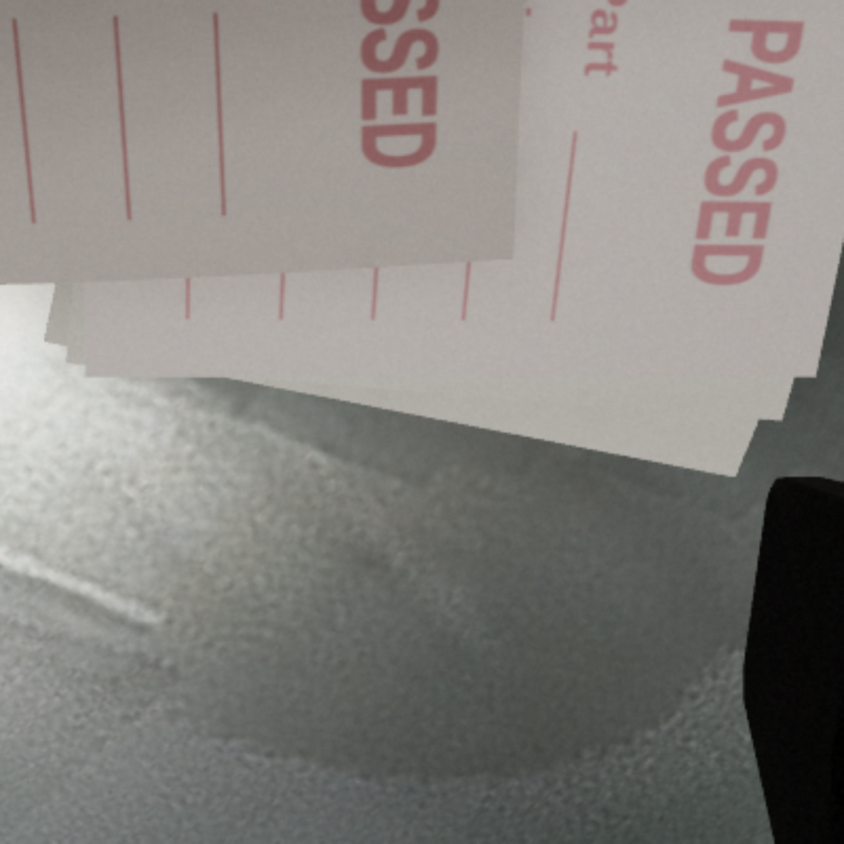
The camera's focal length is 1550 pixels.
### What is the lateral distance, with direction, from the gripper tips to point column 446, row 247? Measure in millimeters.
19 to the right

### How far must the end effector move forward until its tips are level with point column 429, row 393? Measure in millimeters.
107

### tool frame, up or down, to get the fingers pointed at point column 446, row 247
down

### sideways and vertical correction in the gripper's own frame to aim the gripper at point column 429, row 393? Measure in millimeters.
18 to the right; 37 down

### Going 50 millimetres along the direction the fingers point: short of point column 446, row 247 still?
Yes

